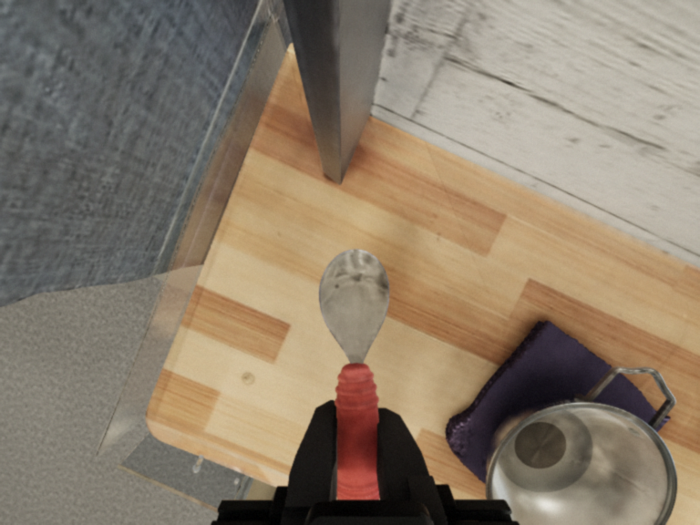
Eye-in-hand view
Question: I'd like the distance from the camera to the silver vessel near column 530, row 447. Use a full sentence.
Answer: From the lens, the silver vessel near column 530, row 447 is about 6.6 inches away.

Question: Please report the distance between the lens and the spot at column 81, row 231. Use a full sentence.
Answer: Seen from the camera, the spot at column 81, row 231 lies at a depth of 4.1 inches.

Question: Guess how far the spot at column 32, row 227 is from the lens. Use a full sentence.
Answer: The camera sees the spot at column 32, row 227 at a depth of 3.5 inches.

